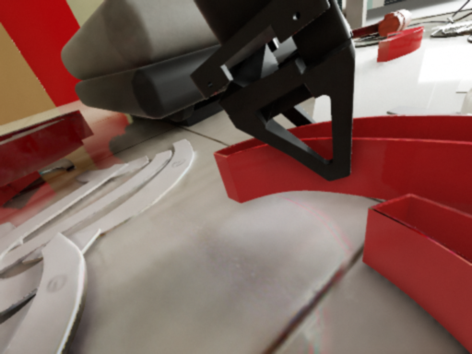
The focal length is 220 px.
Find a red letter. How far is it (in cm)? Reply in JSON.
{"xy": [14, 153], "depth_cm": 26.1}
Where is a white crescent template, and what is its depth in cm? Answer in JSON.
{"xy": [146, 194], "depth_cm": 24.3}
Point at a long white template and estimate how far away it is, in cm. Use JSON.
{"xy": [17, 256], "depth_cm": 20.3}
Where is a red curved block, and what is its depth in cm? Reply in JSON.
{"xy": [390, 46], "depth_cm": 46.9}
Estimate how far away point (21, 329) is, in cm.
13.0
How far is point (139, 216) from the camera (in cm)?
21.7
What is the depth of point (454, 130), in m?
0.127
